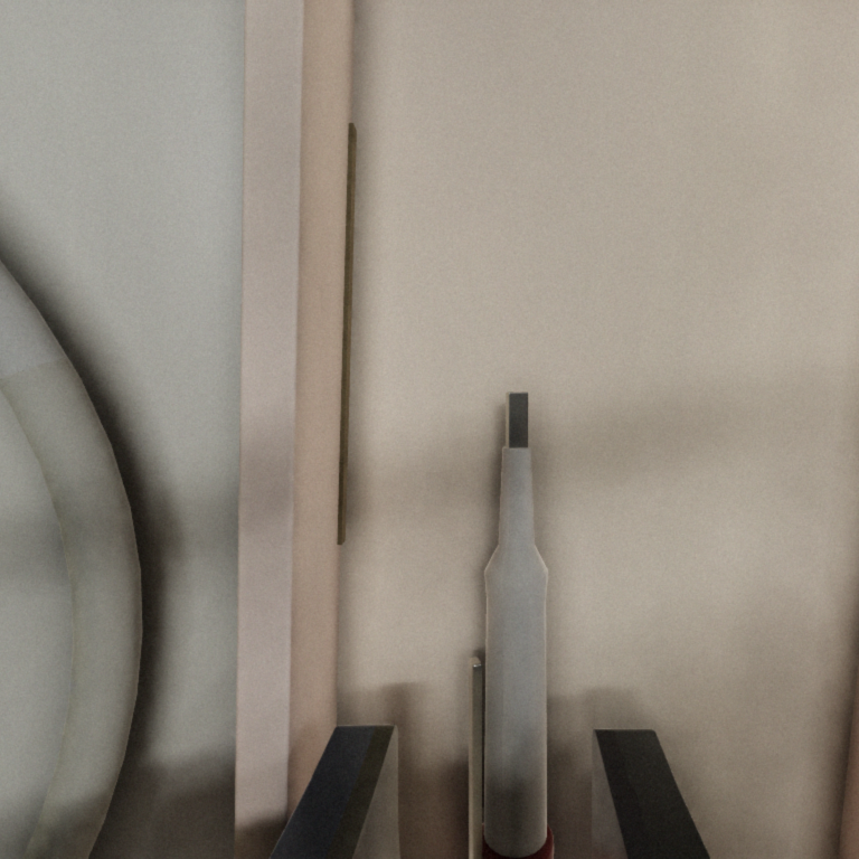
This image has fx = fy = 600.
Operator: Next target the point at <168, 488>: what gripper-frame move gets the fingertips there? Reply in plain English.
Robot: In the end effector's own frame, reaching the point at <168, 488> takes a move of 2.0 inches to the left, 1.4 inches up and 0.8 inches forward.
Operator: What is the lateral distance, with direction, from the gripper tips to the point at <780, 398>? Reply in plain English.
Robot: For the fingers to line up with the point at <780, 398>, the hand should shift 1.6 inches to the right.
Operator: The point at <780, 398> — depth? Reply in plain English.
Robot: Looking through the camera, the point at <780, 398> is about 3.5 inches away.
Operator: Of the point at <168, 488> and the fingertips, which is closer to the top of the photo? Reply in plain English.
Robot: The point at <168, 488> is nearer the top of the photo than the fingertips.
